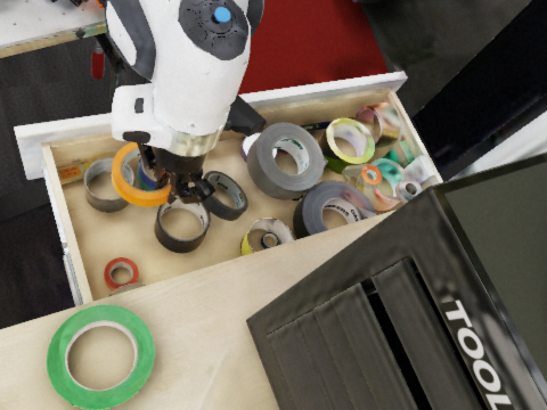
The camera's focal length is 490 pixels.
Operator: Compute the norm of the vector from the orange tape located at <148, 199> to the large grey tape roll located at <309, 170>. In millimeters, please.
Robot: about 325 millimeters
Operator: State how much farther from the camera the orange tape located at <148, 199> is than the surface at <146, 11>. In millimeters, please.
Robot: about 240 millimeters
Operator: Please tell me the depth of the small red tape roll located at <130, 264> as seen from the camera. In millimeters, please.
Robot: about 771 millimeters
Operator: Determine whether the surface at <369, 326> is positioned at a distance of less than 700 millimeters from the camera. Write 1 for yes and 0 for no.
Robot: 1
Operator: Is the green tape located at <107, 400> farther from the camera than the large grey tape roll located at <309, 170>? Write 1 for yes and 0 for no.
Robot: 0
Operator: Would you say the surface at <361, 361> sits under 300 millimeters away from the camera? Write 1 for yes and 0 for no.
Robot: 0
